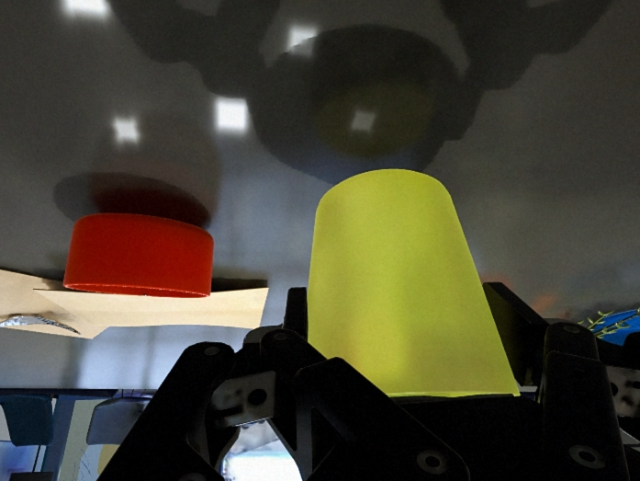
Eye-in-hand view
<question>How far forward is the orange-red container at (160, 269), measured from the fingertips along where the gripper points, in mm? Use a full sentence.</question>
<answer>Looking down the gripper's axis, the fingertips are behind the orange-red container at (160, 269) by 26 millimetres.</answer>
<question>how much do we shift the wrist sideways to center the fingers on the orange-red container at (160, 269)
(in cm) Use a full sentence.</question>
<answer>For the fingers to line up with the orange-red container at (160, 269), the hand should shift 10.1 centimetres to the left.</answer>
